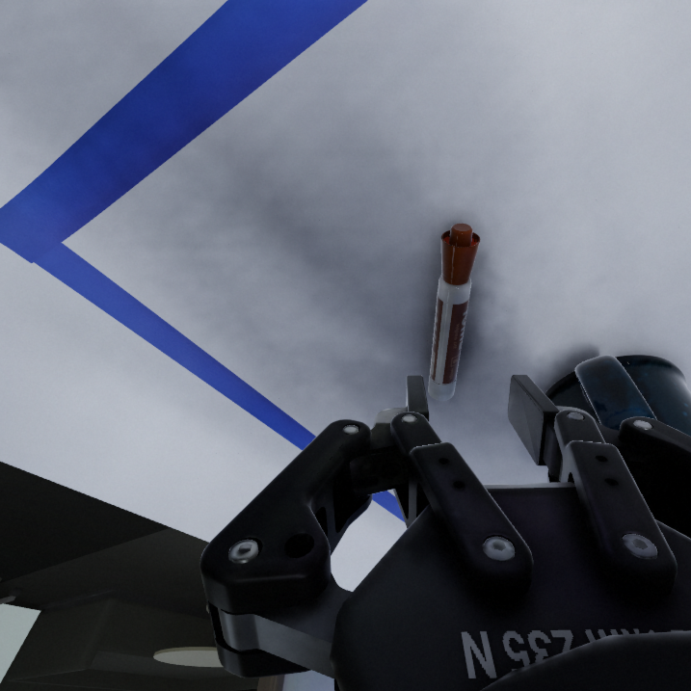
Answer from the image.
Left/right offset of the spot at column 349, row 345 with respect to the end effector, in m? Left: 0.061 m.
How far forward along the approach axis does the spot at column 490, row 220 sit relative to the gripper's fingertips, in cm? 4.2 cm.
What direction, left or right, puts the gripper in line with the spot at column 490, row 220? Right.
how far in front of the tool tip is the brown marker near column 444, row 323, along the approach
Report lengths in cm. 4.8 cm.
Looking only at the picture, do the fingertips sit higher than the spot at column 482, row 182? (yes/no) No.
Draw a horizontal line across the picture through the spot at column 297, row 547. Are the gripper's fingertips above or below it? Above.
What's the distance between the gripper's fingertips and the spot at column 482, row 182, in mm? 98 mm.
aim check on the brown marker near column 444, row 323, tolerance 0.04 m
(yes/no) Yes.
